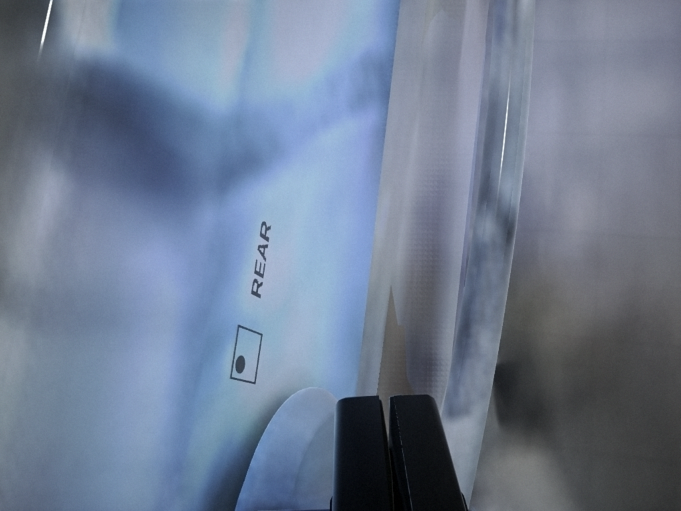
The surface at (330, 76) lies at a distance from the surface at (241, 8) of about 0.04 m.
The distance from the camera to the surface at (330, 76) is 0.16 m.
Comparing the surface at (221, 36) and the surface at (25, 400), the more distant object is the surface at (221, 36).
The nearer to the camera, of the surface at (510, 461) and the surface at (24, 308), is the surface at (24, 308).
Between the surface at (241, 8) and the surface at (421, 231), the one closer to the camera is the surface at (241, 8).
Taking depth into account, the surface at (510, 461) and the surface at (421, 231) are 0.64 m apart.
